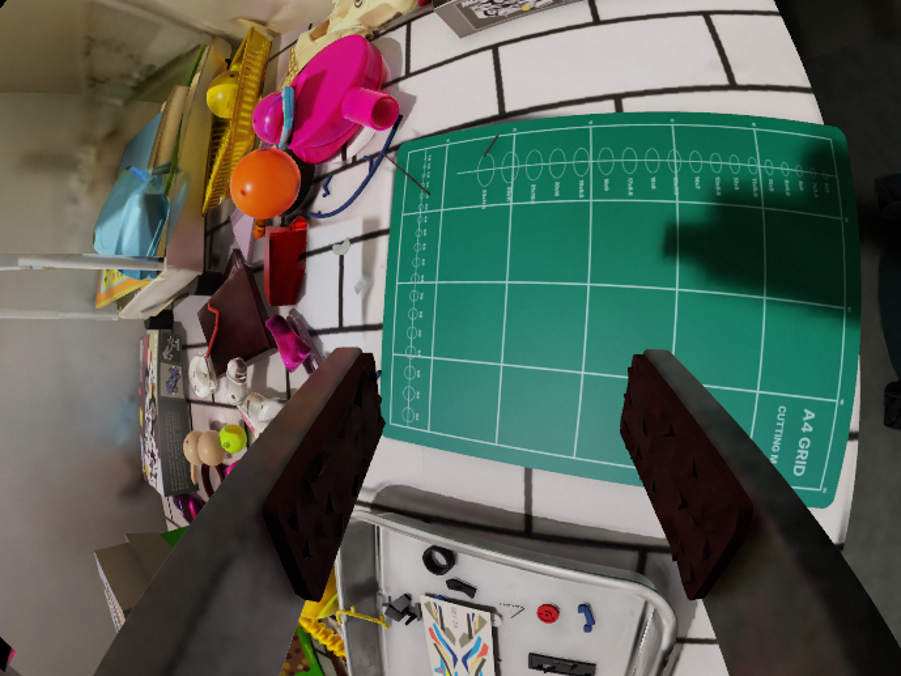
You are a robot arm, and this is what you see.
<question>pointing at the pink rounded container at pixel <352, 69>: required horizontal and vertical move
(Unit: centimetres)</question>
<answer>10.9 cm to the left, 13.7 cm up</answer>
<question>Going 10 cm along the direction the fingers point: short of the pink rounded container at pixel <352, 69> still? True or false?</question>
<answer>true</answer>
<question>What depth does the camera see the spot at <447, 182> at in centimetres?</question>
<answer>about 25.9 cm</answer>
